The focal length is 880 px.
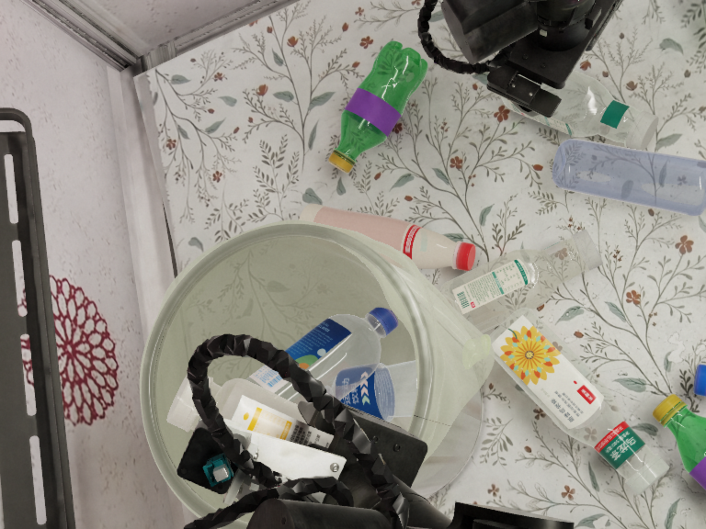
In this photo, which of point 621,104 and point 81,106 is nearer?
point 621,104

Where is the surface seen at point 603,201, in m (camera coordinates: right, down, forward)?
(0.267, -0.067, 0.943)

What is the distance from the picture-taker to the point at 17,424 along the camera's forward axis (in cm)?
72.7

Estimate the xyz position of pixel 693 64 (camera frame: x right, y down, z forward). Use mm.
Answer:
(363, -213, 943)

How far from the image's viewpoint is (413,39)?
107.8 cm

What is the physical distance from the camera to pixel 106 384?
1.00 m

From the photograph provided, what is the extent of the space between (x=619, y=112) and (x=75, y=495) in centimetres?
68.3

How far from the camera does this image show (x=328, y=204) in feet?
3.50

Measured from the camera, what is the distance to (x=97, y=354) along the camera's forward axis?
1.01m

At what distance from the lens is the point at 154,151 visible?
118.8 cm

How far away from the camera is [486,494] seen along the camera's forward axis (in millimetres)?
916

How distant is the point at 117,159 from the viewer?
46.68 inches

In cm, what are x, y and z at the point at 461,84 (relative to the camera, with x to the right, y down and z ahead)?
(12.7, -21.2, 103.9)

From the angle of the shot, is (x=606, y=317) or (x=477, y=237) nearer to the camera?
(x=606, y=317)

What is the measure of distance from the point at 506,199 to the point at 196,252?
0.40 metres

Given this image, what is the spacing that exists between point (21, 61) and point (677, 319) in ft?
2.62

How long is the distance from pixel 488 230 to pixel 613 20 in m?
0.27

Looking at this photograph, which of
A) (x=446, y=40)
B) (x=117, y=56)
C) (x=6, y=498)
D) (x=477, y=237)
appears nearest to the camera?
(x=6, y=498)

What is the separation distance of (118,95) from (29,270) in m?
0.52

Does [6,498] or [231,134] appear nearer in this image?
[6,498]

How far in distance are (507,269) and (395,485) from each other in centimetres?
53.2

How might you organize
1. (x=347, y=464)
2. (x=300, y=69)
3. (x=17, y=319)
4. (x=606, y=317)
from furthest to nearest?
(x=300, y=69)
(x=606, y=317)
(x=17, y=319)
(x=347, y=464)

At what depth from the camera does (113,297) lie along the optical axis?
3.524ft
